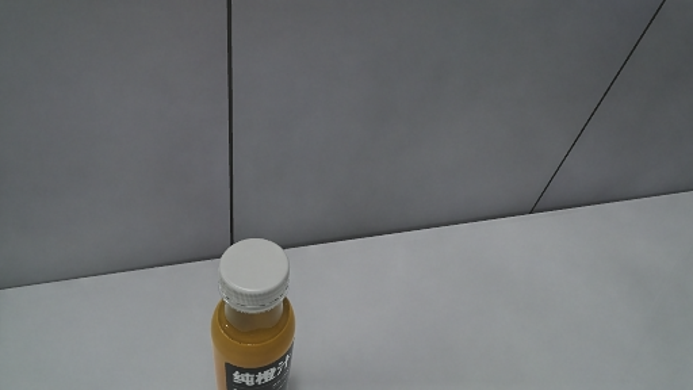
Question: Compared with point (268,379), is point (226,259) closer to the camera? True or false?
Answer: true

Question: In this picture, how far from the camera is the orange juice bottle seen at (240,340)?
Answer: approx. 25.4 cm

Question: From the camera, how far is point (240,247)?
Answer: approx. 24.4 cm

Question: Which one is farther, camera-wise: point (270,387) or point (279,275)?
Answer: point (270,387)

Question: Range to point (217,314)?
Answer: approx. 26.5 cm

